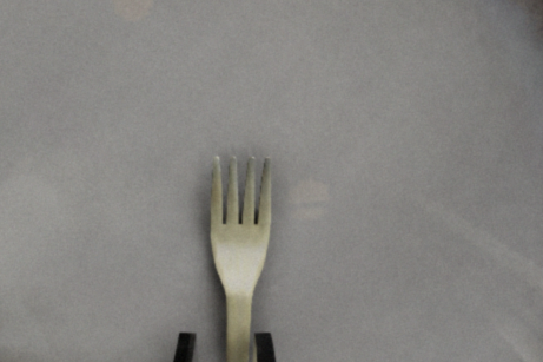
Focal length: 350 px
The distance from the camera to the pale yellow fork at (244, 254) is 14.1 cm.
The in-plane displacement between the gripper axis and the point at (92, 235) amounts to 6.0 cm left and 4.8 cm up.
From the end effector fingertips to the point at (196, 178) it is 7.7 cm.
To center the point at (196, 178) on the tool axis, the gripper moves 1.2 cm left and 7.5 cm up.
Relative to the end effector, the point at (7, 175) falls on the left.
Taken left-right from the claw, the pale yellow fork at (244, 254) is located 0.8 cm right.
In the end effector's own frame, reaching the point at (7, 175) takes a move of 10.3 cm left, 7.5 cm up and 1.6 cm forward.
